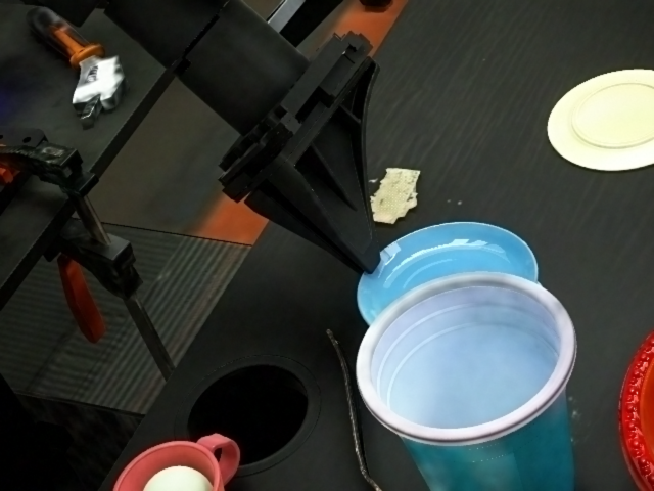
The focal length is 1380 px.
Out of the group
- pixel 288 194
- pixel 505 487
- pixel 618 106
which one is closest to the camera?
pixel 505 487

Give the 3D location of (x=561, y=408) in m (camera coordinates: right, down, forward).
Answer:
(0.104, 0.073, 0.616)

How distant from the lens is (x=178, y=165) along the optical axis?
7.293 feet

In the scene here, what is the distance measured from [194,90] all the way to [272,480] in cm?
21.8

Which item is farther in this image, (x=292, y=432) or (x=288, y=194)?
(x=292, y=432)

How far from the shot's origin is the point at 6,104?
3.488 ft

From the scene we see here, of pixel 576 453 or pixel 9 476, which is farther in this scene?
pixel 9 476

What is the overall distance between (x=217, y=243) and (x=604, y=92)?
1226mm

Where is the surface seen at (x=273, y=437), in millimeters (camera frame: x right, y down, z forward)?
(-35, 126, 912)

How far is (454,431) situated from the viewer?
58.1 centimetres

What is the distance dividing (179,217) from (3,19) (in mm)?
984

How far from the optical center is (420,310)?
0.652 metres

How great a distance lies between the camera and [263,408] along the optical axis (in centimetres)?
89.6

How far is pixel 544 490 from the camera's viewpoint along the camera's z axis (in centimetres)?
63.4

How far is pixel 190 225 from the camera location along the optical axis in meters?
2.107

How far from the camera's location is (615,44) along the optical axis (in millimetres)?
933

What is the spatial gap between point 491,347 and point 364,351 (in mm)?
74
